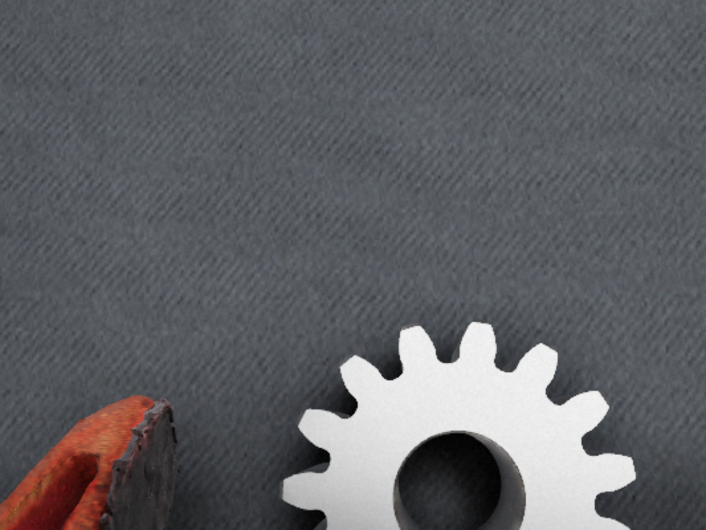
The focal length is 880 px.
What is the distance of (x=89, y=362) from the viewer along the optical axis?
0.135 m

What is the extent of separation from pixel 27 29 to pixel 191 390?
0.065m

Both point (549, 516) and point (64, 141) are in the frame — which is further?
point (64, 141)

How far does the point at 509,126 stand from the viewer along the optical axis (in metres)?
0.137

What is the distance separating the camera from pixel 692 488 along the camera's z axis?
4.95 inches

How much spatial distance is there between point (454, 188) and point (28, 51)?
2.87 inches

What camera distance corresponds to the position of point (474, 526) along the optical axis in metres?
0.127

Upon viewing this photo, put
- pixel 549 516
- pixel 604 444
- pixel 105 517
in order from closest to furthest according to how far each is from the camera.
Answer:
pixel 105 517, pixel 549 516, pixel 604 444

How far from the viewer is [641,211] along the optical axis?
0.133 meters

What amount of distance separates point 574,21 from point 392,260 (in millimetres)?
48

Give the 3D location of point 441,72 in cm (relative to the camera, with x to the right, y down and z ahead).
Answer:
(1.4, -3.1, 13.9)

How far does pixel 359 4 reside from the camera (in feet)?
0.467

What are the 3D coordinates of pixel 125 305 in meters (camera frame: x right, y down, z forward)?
(-0.035, 0.006, 0.136)

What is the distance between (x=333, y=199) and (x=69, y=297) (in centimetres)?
4.3

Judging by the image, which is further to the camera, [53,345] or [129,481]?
[53,345]

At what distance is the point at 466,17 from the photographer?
14.1 cm

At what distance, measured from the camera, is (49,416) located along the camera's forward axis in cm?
13.4
